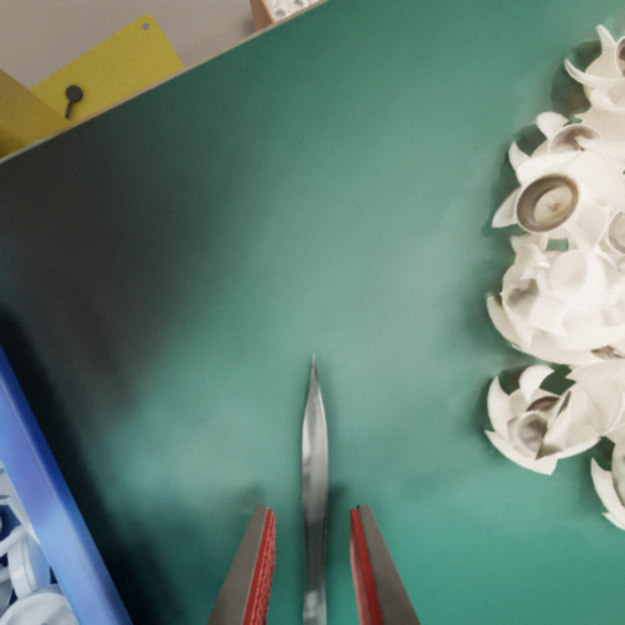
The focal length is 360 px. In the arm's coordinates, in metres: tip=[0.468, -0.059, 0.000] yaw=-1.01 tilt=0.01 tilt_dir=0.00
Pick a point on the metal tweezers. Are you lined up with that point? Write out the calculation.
Metal tweezers: at (311, 486)
Spot straight below the gripper: (312, 503)
Offset right in the picture ≈ -0.001 m
Offset up in the picture ≈ 0.008 m
Picture right, in the arm's axes = (cos(yaw), sin(yaw)) = (cos(-1.01), sin(-1.01)) = (0.532, -0.847)
Picture up, in the arm's axes = (-sin(yaw), cos(yaw)) = (0.847, 0.532)
Move = offset right · picture right + offset up · picture up = -0.001 · (0.532, -0.847) + 0.008 · (0.847, 0.532) = (0.006, 0.005) m
Target = tip + move = (0.468, -0.059) + (0.006, 0.005) = (0.474, -0.054) m
Length of the move = √(0.006² + 0.005²) = 0.008 m
Lined up (within 0.02 m)? 0.008 < 0.02, so yes
